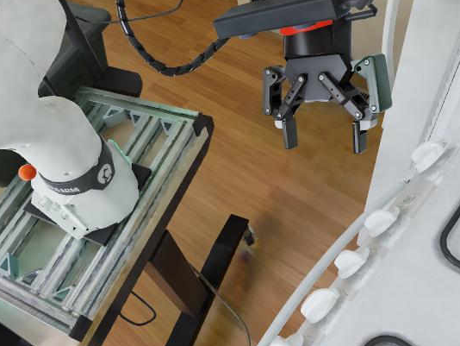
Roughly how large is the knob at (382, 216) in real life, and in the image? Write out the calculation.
Real size ≈ 4.6 cm
Edge pixels: (367, 232), (392, 207)
Size in the image = sqrt((392 - 367)^2 + (232 - 207)^2) = 35 px
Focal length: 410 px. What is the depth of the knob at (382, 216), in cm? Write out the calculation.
Depth = focal length * real size / size in the image = 410 * 4.6 / 35 = 53.9 cm
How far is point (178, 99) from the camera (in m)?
2.015
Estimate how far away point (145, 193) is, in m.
0.780
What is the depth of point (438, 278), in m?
0.440
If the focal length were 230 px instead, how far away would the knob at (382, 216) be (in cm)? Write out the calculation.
Depth = focal length * real size / size in the image = 230 * 4.6 / 35 = 30.2 cm
